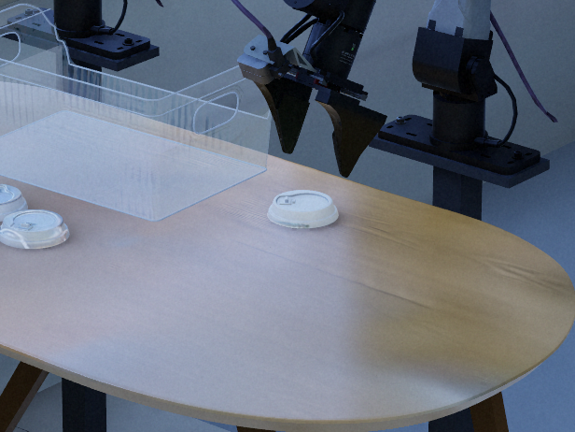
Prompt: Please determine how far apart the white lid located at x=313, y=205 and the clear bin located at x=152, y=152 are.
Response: Roughly 0.20 m

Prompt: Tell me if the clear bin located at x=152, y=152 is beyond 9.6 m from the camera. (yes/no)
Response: No

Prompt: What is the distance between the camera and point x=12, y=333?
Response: Roughly 3.80 m

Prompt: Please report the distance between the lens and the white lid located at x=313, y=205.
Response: Roughly 4.09 m

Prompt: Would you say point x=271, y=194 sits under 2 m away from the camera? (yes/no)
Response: No

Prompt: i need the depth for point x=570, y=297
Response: Roughly 3.89 m

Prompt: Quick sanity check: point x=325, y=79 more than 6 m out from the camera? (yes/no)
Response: No

